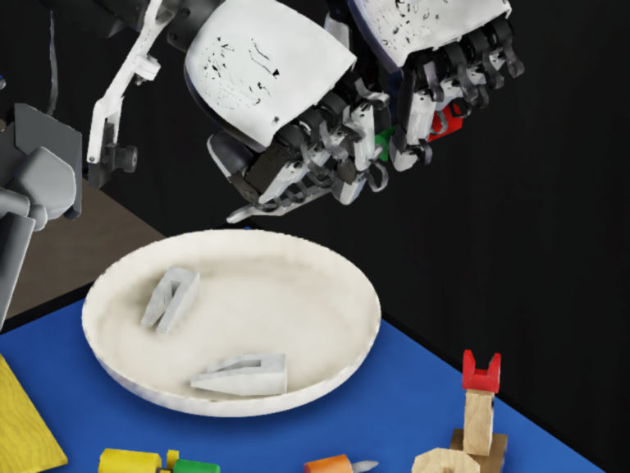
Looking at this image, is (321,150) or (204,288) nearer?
(321,150)

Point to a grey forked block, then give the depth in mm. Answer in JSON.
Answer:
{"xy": [241, 377], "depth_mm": 1594}

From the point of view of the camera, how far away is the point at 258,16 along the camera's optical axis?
154.3 cm

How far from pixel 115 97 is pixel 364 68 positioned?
0.185m

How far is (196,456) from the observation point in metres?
1.558

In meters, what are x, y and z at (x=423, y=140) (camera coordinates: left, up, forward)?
(-0.071, 0.062, 1.614)

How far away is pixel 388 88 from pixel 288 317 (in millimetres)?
226

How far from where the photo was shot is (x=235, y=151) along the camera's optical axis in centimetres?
156.0

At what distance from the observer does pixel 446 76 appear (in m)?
1.596

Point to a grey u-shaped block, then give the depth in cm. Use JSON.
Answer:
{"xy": [178, 298], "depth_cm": 166.3}

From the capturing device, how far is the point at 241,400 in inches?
61.40

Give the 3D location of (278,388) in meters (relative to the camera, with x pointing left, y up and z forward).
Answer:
(0.024, -0.098, 1.599)

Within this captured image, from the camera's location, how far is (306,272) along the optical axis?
171.0cm

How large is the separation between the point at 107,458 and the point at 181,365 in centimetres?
23.9

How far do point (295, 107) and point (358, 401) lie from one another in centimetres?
21.0

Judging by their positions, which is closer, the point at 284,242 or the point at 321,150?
the point at 321,150

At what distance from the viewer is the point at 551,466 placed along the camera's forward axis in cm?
155.2

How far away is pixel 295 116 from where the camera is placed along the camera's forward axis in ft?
4.981
